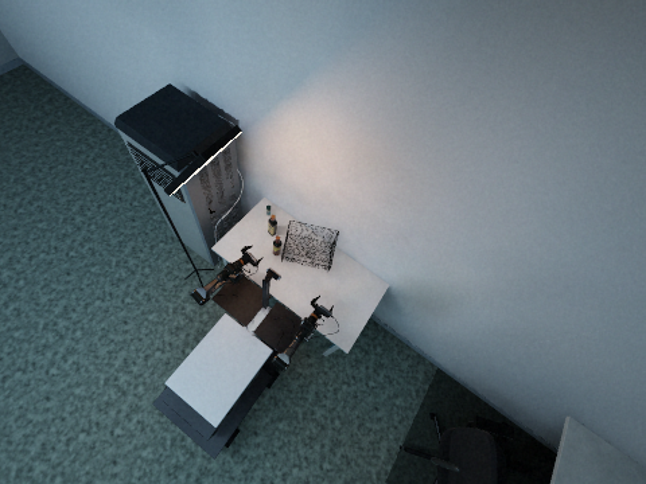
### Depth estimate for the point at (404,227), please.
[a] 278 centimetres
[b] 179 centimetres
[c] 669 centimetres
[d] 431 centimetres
b

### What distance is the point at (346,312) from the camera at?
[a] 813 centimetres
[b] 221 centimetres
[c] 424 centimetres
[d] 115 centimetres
b

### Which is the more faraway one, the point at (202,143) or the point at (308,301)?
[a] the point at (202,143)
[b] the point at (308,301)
b

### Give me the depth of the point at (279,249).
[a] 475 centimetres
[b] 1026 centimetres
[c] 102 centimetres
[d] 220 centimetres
d

